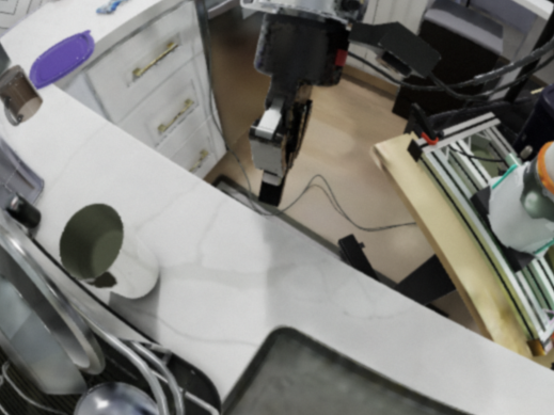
Operator: Between the cup at pixel (105, 233) and the drawer at pixel (132, 65), which is further from where the shot was taken? Reply in plain English.
Robot: That's the drawer.
Operator: The surface at (437, 6) or the surface at (484, 230), which one's closer? Reply in plain English.
Robot: Pretty sure it's the surface at (484, 230).
Operator: Need the closer of the surface at (92, 115) and the surface at (237, 333) to the camera. Reply in plain English.
Robot: Should be the surface at (237, 333).
Operator: Can you tell if the surface at (46, 223) is closer to the camera than the brown mug at pixel (16, 99)? True or false?
Robot: True.
Operator: what is distance of the surface at (357, 149) to the camera
Reply in plain English.
Robot: I'd estimate 155.1 centimeters.
Operator: How far is the surface at (211, 72) from me, looking through this camera? Reply in plain English.
Robot: Estimated at 99.0 centimeters.
Operator: distance from the surface at (92, 115) to the drawer at pixel (132, 65)? Reply in plain English.
Robot: About 36.3 centimeters.
